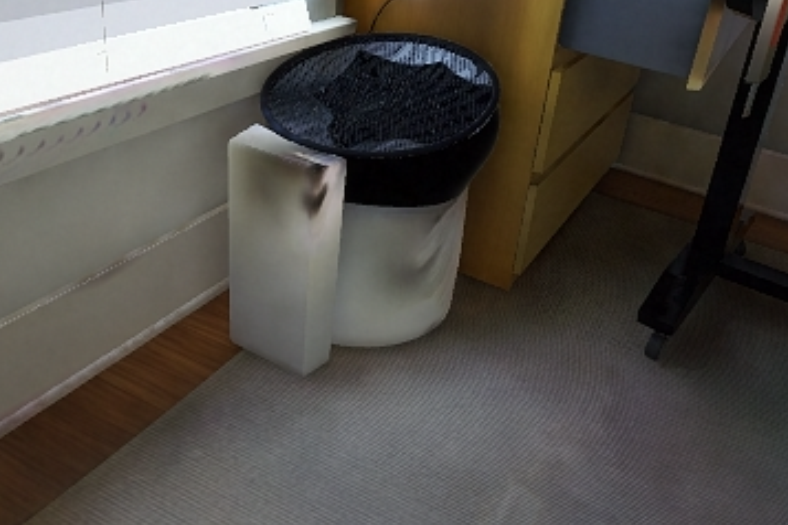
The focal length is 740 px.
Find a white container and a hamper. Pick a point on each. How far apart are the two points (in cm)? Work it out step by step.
White container: pixel (294, 263), depth ≈ 114.1 cm
Hamper: pixel (422, 250), depth ≈ 125.3 cm
Gap in the image plane ≈ 19.2 cm
Depth gap = 125.3 - 114.1 = 11.2 cm
Distance = √(gap in the image plane² + depth gap²) = √(19.2² + 11.2²) = 22.2 cm
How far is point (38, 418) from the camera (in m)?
1.080
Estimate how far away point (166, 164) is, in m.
1.197
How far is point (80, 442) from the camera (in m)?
1.052
